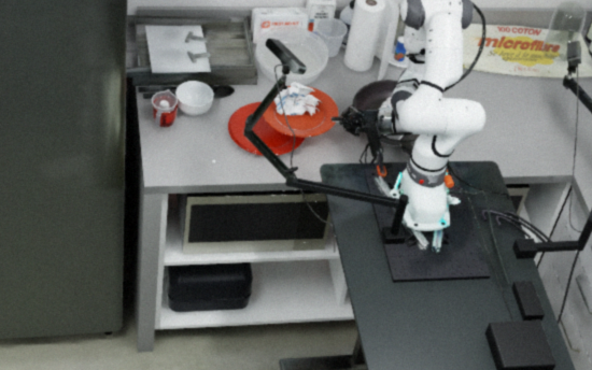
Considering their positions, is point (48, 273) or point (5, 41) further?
point (48, 273)

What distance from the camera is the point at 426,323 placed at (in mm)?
3392

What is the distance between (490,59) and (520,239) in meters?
1.070

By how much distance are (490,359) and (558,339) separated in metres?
0.232

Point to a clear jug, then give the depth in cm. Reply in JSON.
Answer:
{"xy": [161, 95], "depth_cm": 399.8}

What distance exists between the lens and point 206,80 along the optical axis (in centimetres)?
416.6

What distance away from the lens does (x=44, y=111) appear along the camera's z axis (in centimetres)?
358.1

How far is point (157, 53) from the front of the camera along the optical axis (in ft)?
13.632

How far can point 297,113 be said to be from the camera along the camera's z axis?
3.990m

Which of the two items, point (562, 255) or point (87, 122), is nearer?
point (87, 122)

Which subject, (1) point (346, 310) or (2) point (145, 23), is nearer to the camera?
(2) point (145, 23)

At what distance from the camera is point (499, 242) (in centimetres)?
365.0

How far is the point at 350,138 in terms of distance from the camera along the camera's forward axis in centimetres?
409.0

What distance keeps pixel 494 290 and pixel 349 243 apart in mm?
457

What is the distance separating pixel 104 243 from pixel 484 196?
132.3cm

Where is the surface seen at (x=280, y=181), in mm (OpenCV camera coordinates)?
(-52, -12, 3907)

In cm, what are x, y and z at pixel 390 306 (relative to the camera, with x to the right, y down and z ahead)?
(27.4, 35.2, 341.8)

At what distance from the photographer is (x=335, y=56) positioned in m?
4.382

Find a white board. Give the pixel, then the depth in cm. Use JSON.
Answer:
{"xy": [172, 57], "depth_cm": 414.4}
